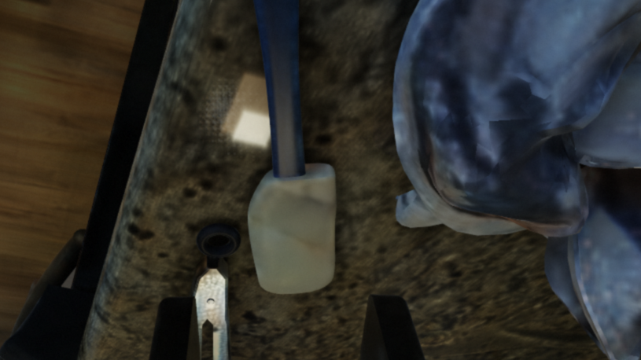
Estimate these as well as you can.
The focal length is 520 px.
[request] How far away from the fingertips is the silicone scraper located at (303, 251)? (Unit: meters) Round it. Digits only.
[reply] 0.16
[request] How far away from the fingertips is the spot at (568, 203)? (Unit: meters) Round it. Digits only.
[reply] 0.10
[request] How far away from the fingertips is the spot at (320, 5)? (Unit: meters) Round it. Digits only.
[reply] 0.11
[request] How far away from the fingertips is the spot at (200, 325)? (Unit: meters) Round it. Digits only.
[reply] 0.19
